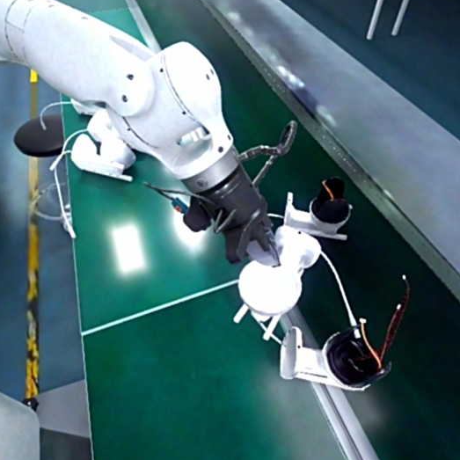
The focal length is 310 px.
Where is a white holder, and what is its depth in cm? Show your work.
Location: (263, 283)
Opposite edges: (252, 314), (301, 231)
Size in pixels = sqrt((301 - 252)**2 + (314 - 231)**2) = 96 px
Real size ~ 14.8 cm
Distance = focal length * real size / size in pixels = 310 * 14.8 / 96 = 47.8 cm
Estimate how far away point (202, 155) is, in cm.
32.8
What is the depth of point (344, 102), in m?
1.088
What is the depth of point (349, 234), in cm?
74.8
